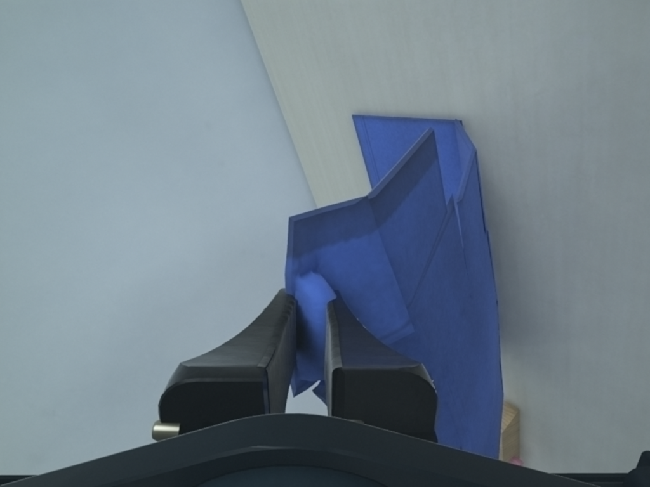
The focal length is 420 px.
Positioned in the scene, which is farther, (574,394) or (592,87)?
(574,394)

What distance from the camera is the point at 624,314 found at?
1.172ft

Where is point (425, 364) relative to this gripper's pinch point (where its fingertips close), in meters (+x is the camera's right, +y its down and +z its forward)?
(0.060, 0.037, 0.064)

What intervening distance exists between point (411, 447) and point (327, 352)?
0.066 meters

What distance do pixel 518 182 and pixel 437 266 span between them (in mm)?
183

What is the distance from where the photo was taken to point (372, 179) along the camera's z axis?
1.656 feet

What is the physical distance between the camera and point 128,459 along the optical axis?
7.5 cm

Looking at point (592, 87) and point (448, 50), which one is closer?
point (592, 87)

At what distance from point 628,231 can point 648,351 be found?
0.122 meters

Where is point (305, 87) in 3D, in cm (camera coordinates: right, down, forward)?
(-2.3, -18.8, 51.1)

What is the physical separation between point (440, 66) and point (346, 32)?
11.0 centimetres

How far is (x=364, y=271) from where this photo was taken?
0.164 metres

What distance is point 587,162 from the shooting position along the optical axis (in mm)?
308

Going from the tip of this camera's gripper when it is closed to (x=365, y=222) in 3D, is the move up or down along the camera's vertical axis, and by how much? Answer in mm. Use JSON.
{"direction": "up", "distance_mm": 36}

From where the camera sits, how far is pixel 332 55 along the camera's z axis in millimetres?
444

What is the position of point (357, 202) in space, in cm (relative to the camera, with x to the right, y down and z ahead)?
(1.2, -1.5, 15.3)

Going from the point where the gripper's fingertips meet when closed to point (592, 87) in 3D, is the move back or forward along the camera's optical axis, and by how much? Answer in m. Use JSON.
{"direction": "forward", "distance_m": 0.112}

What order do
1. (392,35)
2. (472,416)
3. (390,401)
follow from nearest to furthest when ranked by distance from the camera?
(390,401)
(472,416)
(392,35)

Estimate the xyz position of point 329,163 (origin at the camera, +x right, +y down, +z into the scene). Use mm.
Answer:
(6, -107, 568)

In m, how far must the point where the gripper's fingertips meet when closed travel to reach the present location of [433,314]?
0.089

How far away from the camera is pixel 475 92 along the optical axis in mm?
344

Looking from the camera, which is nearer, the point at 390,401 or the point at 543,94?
the point at 390,401

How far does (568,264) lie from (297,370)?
30.4 centimetres

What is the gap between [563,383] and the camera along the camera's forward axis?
1.527 feet

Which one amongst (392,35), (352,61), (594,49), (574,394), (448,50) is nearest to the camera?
(594,49)

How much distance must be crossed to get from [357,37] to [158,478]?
41.3 cm

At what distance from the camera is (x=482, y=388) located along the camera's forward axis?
32.7 cm
